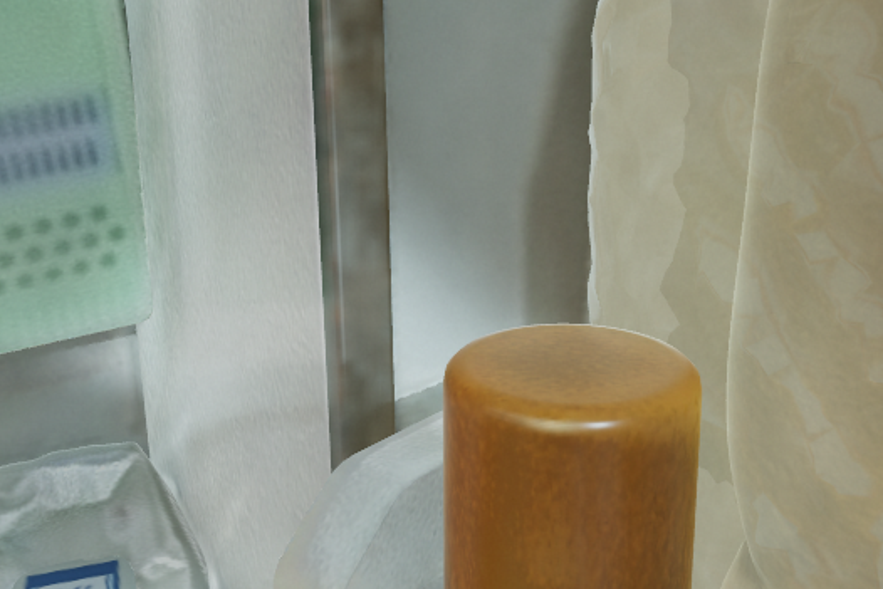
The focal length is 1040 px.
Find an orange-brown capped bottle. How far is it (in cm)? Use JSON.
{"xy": [615, 546], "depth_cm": 12.0}
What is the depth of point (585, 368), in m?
0.127
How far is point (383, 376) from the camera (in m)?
0.335
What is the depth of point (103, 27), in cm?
44.3
